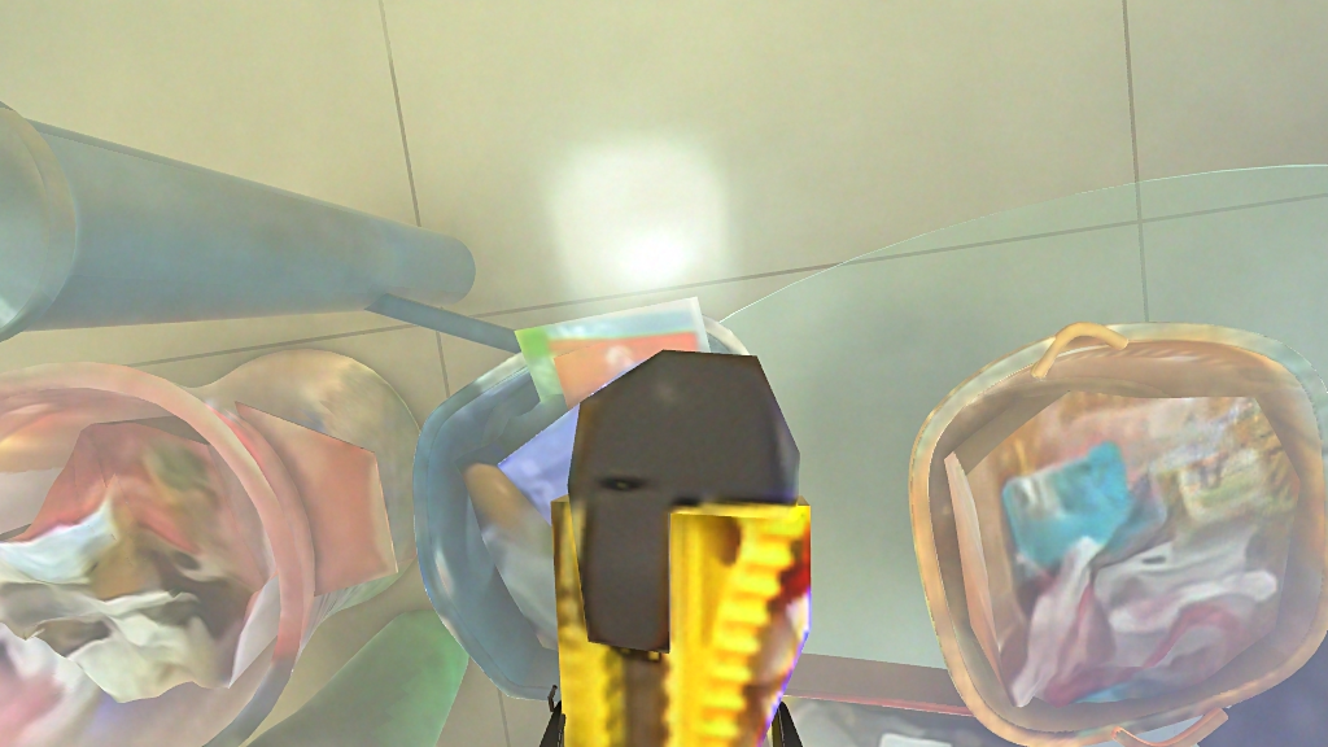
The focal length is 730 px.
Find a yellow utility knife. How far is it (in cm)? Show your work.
Pixel: (711, 665)
Opposite edges: (552, 550), (810, 546)
Apparent size = sqrt((810 - 552)**2 + (550 - 546)**2) = 258 px
Actual size ~ 3.6 cm
Distance from the camera = focal length * actual size / apparent size = 730 * 3.6 / 258 = 10.2 cm
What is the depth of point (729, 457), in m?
0.10
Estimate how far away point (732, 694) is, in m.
0.10
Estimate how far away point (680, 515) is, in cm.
10.0
